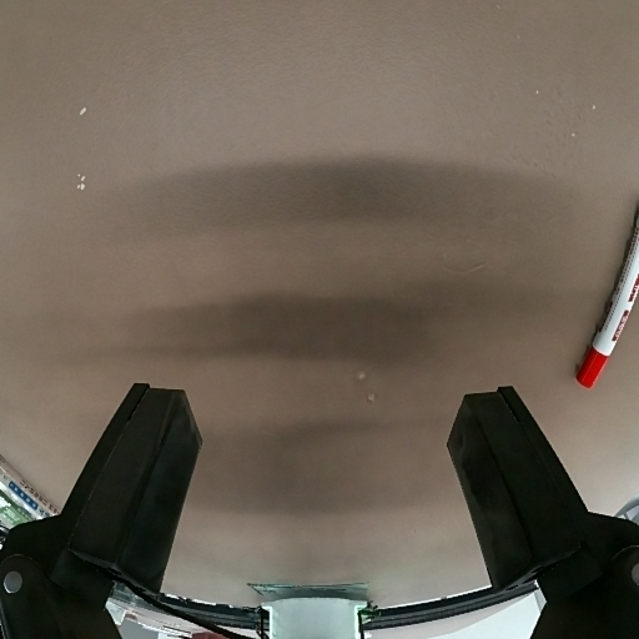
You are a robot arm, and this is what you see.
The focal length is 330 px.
Input: Tell me how far the end effector's fingertips are from pixel column 399, row 351.
(1) 7 centimeters (2) 10 centimeters
Output: 2
Input: Give the up/down error between the gripper's forward axis and pixel column 162, row 190, measured in the wrist camera view.
(1) up: 5 centimeters (2) down: 5 centimeters
Output: 1
Input: How far the fingers are from the whiteboard marker located at column 617, row 308?
(1) 21 centimeters (2) 10 centimeters (3) 2 centimeters (4) 5 centimeters
Output: 1
Input: L/R offset to pixel column 162, row 190 from the tips?
(1) right: 8 centimeters (2) left: 8 centimeters
Output: 2
Input: Figure out whether pixel column 85, row 350 lies left or right of the hand.
(1) left (2) right
Output: 1
Input: how far do the fingers have to go forward to get to pixel column 85, row 350
(1) 3 centimeters (2) 5 centimeters (3) 12 centimeters (4) 8 centimeters
Output: 4
